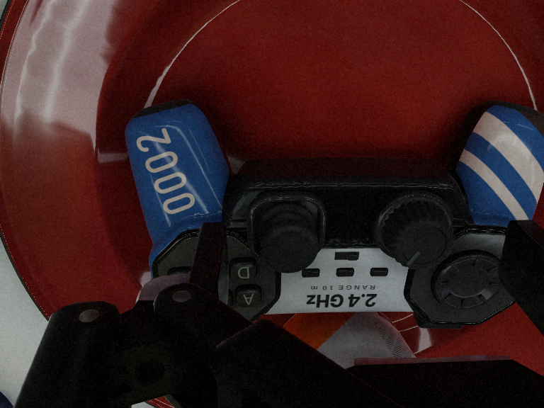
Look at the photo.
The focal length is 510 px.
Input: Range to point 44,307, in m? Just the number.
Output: 0.206
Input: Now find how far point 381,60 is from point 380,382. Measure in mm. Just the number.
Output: 128
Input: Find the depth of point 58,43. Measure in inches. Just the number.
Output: 6.5
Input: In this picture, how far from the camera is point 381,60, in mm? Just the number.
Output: 186
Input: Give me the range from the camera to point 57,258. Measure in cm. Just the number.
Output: 20.2
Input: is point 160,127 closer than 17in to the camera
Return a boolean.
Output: true
